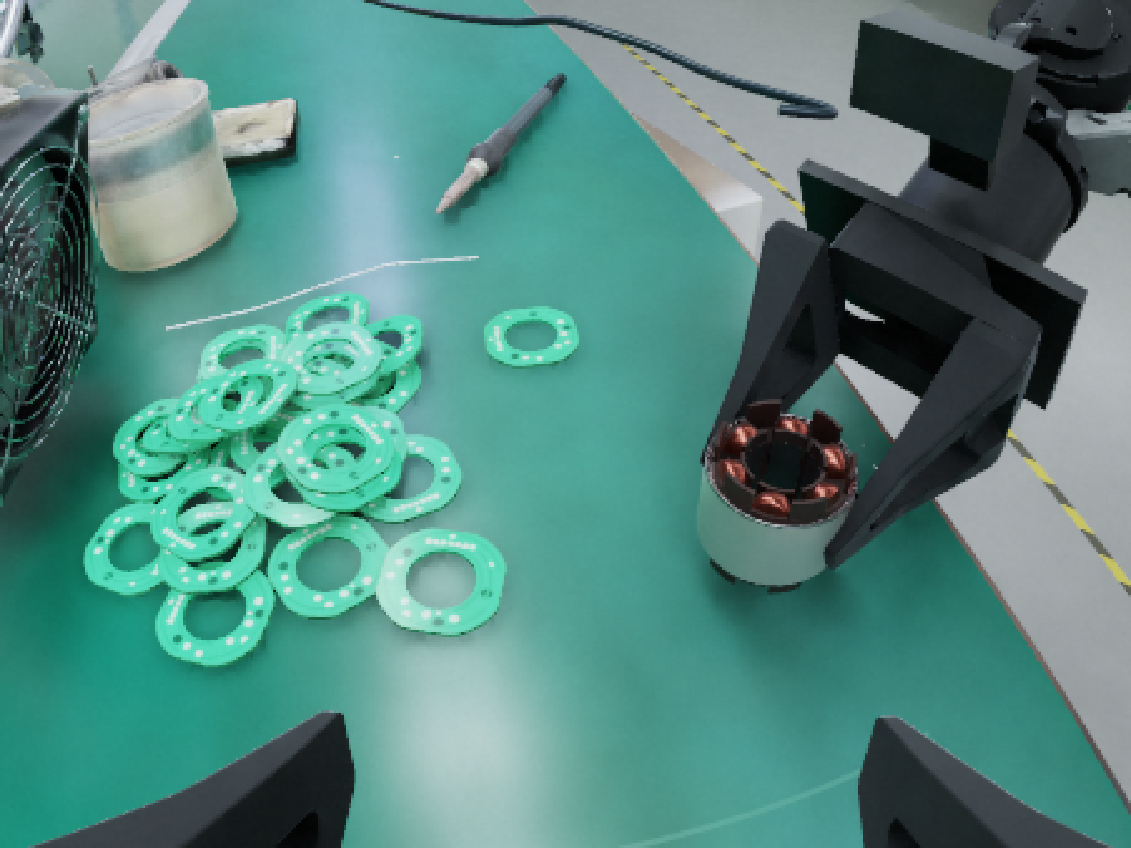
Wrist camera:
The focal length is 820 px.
closer: the copper wound silver stator at column 776, row 482 or the ring board at column 302, row 430 - the copper wound silver stator
less depth (the black cable at column 823, row 109 vs the cleaning sponge at column 249, row 124) - the black cable
width (the copper wound silver stator at column 776, row 482) - 42 millimeters
the black cable at column 823, row 109 distance from the ring board at column 302, row 430 - 255 millimeters
